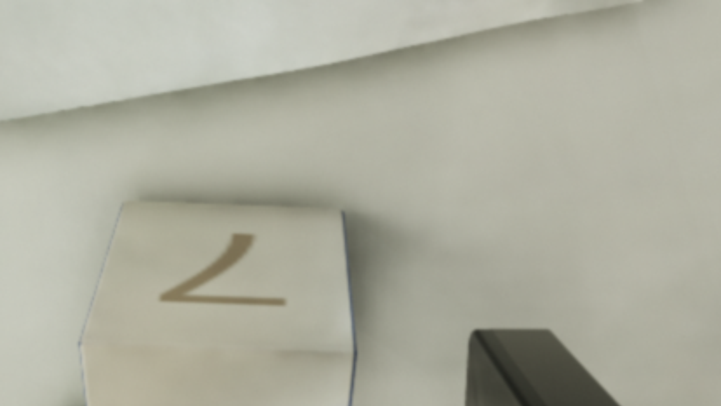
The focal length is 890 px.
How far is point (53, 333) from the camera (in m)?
0.134
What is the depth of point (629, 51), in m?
0.109
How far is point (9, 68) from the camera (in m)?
0.105
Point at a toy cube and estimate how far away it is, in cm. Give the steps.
Position in the image: (180, 300)
Endpoints: (80, 361), (355, 372)
Size in the image = √((355 - 80)² + (372 - 361)²) = 275 px
Physical size ≈ 3.0 cm
Distance = focal length × physical size / size in the image = 890 × 3.0 / 275 = 9.7 cm
